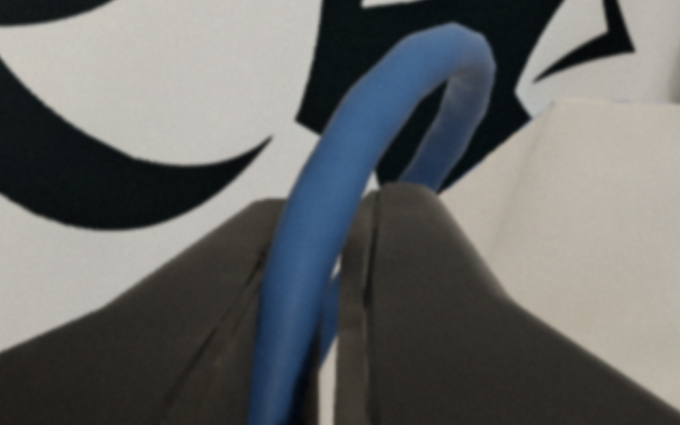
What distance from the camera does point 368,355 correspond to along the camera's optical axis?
71 mm

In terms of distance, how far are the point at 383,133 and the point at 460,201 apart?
158mm

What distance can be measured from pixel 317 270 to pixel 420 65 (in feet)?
0.07

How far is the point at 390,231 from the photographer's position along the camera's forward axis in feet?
0.31

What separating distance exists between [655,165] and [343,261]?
202mm

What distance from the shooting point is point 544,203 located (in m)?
0.28

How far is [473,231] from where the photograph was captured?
26.7 cm

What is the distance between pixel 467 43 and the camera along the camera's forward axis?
0.11 metres

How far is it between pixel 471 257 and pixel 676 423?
3.0 centimetres

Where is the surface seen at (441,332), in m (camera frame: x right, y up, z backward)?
(0.005, -0.006, -0.073)

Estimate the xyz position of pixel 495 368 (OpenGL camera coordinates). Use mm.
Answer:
(7, -7, -67)

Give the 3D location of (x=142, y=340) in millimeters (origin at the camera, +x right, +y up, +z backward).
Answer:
(-9, -6, -75)

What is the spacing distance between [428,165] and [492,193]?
4.53 inches

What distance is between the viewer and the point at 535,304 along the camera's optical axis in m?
0.31

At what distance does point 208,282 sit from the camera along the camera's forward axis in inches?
3.42

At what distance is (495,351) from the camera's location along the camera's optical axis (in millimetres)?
70

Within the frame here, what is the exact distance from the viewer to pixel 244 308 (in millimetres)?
79
